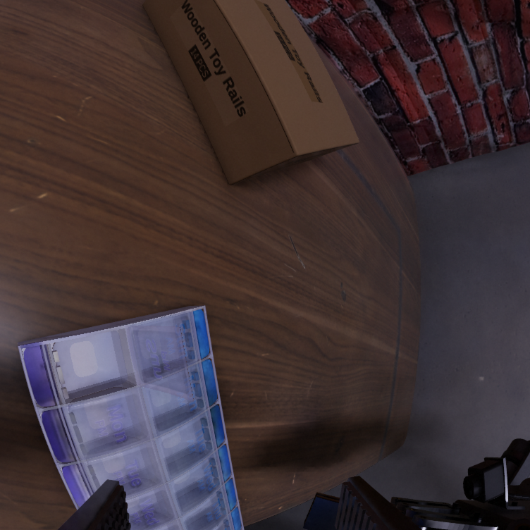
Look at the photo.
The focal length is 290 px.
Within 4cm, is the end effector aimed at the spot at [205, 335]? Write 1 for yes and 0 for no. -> 0
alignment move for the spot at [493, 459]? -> 17.1cm to the right, 2.6cm down
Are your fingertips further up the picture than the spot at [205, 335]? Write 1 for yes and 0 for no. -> 0
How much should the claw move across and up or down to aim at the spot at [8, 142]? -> 12.5cm to the left, 16.7cm up
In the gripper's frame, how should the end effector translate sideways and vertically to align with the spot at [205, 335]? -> 1.5cm to the left, 6.2cm up
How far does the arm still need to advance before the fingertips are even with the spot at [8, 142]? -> Around 0.7cm
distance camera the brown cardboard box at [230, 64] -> Around 16.3cm
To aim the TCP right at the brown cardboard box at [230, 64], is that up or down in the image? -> Up
